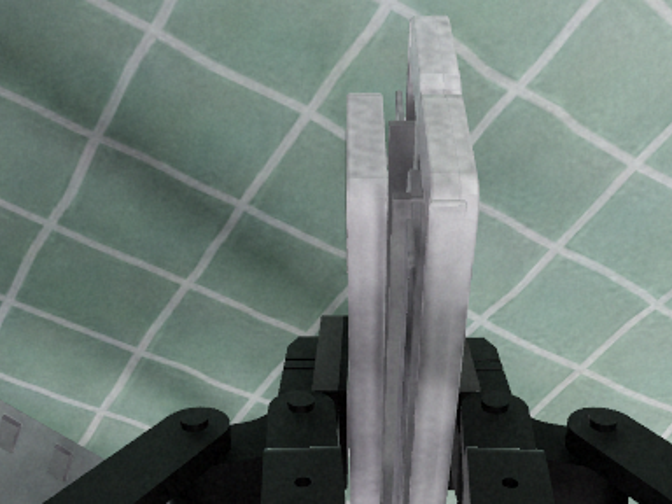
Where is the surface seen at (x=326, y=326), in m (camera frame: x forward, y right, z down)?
(0.196, -0.002, 0.016)

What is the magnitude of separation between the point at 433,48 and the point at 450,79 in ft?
0.035

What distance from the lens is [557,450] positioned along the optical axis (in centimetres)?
15.7

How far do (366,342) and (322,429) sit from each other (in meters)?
0.021

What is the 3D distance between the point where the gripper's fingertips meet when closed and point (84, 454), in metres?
0.102

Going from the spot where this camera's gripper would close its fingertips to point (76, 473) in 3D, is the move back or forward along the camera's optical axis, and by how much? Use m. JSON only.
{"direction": "forward", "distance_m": 0.047}

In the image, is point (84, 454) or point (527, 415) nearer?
point (527, 415)

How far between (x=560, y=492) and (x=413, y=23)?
0.287 ft

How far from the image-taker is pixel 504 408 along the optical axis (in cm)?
15.9

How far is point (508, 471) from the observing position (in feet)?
0.441

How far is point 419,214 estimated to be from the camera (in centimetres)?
14.8

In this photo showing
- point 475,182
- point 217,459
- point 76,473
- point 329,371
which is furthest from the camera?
point 76,473

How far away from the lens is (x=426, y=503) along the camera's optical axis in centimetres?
17.3

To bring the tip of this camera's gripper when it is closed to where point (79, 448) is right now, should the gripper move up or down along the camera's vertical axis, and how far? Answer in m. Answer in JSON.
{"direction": "down", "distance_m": 0.029}

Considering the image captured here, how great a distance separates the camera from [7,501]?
0.227 meters

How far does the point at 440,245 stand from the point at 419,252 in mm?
23

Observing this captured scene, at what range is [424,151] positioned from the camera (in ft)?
0.454

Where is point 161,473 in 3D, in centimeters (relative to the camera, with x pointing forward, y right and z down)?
(14.4, -2.8, 3.5)

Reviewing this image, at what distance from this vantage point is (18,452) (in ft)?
0.779

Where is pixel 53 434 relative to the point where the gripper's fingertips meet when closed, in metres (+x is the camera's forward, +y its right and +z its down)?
(0.048, -0.089, 0.024)

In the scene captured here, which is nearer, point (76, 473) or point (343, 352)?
point (343, 352)

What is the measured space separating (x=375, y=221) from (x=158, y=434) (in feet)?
0.186

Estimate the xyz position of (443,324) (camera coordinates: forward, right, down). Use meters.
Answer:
(0.141, 0.017, 0.011)

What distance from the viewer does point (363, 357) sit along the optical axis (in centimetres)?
14.7

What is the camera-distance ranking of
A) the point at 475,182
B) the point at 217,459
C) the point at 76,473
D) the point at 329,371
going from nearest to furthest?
the point at 475,182 < the point at 217,459 < the point at 329,371 < the point at 76,473

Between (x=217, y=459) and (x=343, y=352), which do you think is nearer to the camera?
(x=217, y=459)
